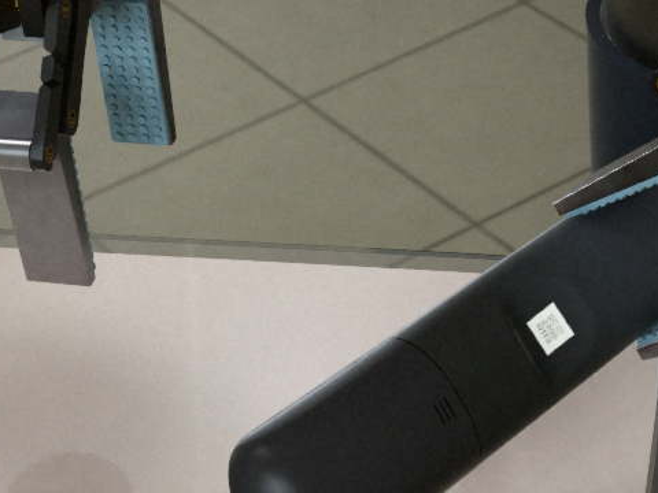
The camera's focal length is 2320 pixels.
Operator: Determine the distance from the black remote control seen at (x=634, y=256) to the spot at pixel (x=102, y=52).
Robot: 20.1 centimetres
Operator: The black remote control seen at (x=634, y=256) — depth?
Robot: 77.5 centimetres
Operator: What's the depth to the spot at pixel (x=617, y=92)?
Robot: 109.8 centimetres
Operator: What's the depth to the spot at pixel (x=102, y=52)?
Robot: 82.1 centimetres
